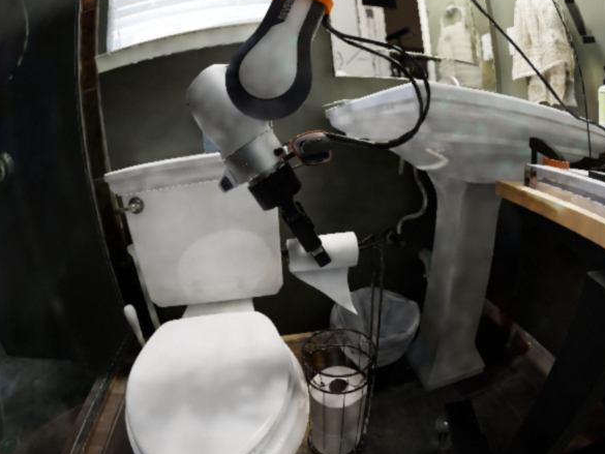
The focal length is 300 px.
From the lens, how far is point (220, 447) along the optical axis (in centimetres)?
33.1

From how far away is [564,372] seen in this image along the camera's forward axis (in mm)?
246

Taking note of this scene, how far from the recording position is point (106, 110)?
77.8 cm

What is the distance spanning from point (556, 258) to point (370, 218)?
72.4 centimetres

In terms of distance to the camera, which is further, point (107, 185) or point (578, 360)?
point (107, 185)

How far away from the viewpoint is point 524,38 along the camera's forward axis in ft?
2.233

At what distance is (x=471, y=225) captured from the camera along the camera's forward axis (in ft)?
2.490

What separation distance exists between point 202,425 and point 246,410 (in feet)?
0.248

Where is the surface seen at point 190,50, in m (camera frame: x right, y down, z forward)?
(-0.336, -0.556, 0.776)

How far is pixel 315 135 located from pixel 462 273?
25.79 inches

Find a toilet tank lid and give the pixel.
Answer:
(171, 175)

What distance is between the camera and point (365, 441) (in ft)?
2.305

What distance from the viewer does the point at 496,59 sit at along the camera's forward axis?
0.919 meters

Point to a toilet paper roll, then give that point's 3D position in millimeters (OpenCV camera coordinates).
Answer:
(350, 445), at (129, 551, 615)

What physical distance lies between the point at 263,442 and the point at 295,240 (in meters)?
0.325

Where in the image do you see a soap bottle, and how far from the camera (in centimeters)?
[602, 120], 48.0 centimeters

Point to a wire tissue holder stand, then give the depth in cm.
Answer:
(371,364), 53.4 cm

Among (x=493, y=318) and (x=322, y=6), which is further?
(x=493, y=318)

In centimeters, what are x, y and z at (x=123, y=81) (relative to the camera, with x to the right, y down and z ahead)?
(-56.1, -48.0, 76.3)

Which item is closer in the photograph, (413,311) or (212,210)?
(212,210)

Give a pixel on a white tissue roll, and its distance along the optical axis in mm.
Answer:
[346,251], 481 mm

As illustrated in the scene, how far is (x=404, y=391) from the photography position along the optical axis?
87.4 cm
